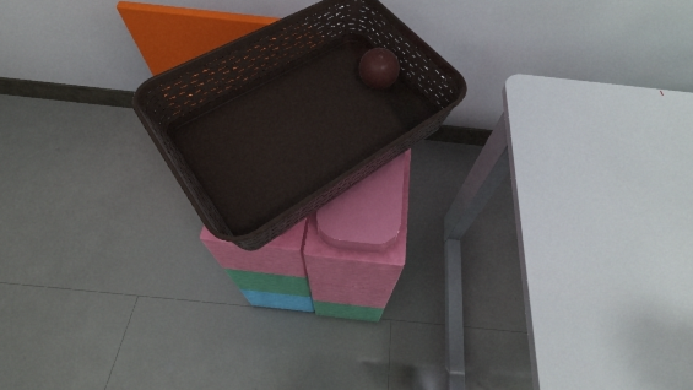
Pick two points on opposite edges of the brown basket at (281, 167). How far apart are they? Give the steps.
Real size ≈ 44.0 cm
Edges: (177, 181), (408, 27)
Size in the image = sqrt((408 - 177)^2 + (181 - 27)^2) = 278 px
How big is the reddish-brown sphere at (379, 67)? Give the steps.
Real size ≈ 7.1 cm
Edges: (379, 47), (379, 89)
Size in the image = 89 - 47 = 42 px
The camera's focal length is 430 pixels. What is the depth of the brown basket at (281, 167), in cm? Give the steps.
Depth = focal length * real size / size in the image = 430 * 44.0 / 278 = 68.1 cm
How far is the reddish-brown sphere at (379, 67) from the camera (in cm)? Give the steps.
Depth = focal length * real size / size in the image = 430 * 7.1 / 42 = 72.7 cm
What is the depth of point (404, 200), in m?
0.707
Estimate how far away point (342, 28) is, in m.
0.808
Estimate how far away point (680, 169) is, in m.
0.646
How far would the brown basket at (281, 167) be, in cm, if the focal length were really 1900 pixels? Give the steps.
Depth = focal length * real size / size in the image = 1900 * 44.0 / 278 = 300.7 cm
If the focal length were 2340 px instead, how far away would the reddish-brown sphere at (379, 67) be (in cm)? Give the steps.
Depth = focal length * real size / size in the image = 2340 * 7.1 / 42 = 395.6 cm
